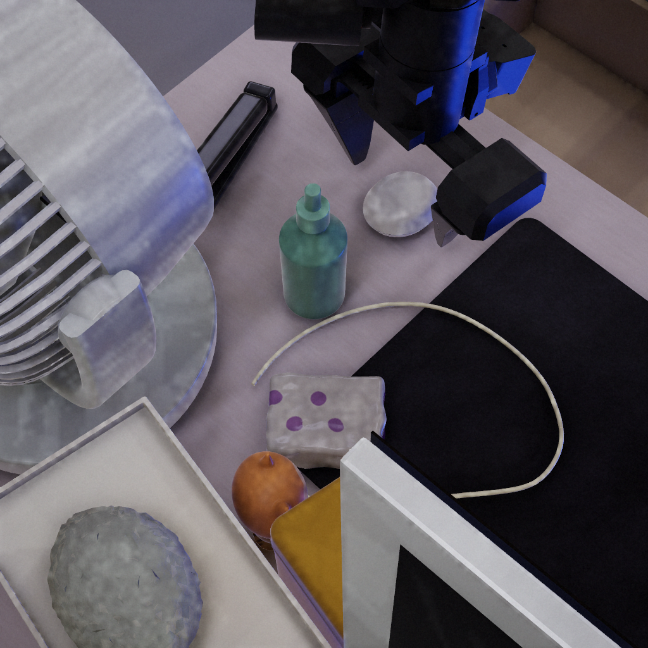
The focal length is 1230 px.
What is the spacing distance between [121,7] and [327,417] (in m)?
1.401

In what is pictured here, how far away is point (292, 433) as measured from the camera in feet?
2.489

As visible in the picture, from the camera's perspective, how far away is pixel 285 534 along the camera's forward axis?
2.033ft

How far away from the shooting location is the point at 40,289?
741mm

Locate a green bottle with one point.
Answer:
(320, 292)

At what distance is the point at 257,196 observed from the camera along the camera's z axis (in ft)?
2.900

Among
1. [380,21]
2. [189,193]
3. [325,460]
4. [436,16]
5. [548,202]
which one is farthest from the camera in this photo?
[380,21]

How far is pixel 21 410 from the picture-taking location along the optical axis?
2.498 feet

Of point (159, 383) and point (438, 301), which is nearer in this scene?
point (159, 383)

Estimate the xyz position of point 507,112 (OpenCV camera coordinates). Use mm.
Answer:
(174, -201, 1170)

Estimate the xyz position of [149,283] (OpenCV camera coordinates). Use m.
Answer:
(-0.093, -0.021, 0.654)

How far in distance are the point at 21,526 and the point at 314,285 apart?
9.83 inches

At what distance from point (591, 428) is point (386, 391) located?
0.437ft

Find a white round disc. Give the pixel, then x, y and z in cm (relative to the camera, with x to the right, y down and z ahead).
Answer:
[387,202], at (4.4, -8.4, 84.9)

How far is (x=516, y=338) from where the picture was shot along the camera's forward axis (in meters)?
0.819

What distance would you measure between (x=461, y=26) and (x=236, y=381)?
0.273 meters

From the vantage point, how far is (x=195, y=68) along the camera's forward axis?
1930 millimetres

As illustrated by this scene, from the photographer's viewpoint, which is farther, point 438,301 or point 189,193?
point 438,301

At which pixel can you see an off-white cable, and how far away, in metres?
[278, 352], 0.815 metres

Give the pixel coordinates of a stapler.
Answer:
(216,152)

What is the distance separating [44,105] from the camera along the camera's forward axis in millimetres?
576
